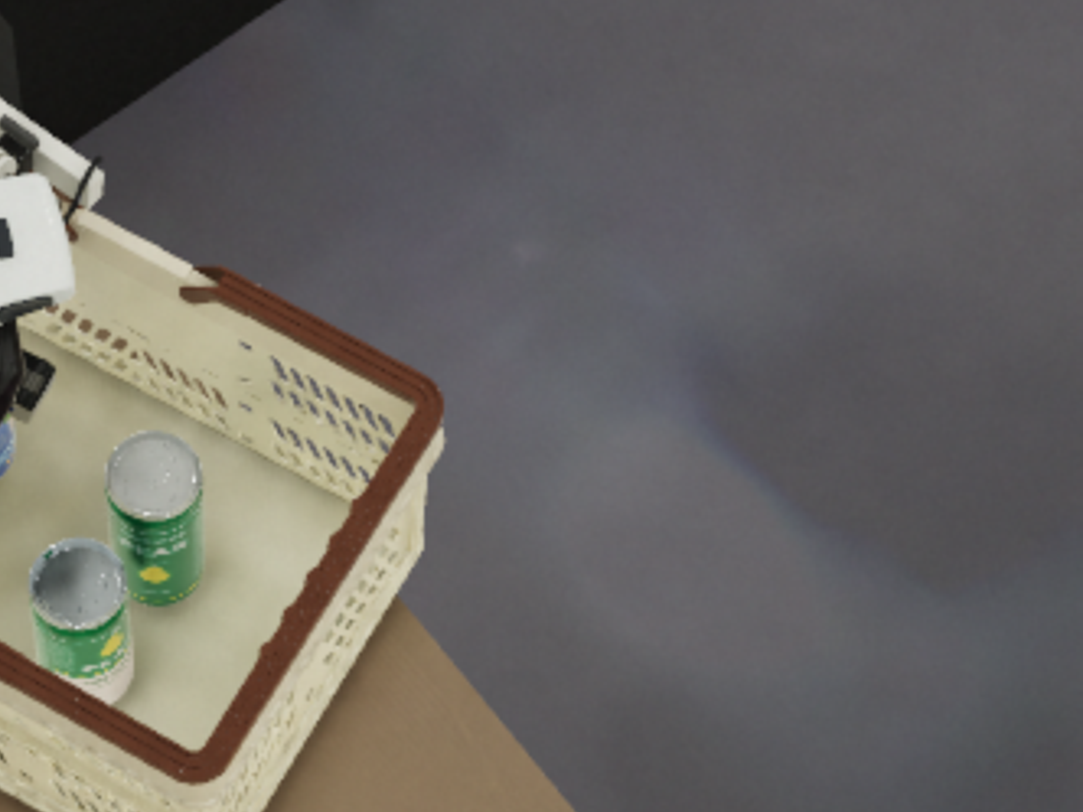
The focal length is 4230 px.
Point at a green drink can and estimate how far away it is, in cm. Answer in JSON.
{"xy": [63, 572], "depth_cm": 225.0}
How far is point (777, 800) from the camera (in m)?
3.252
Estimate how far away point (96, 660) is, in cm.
227.8
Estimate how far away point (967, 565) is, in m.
3.320
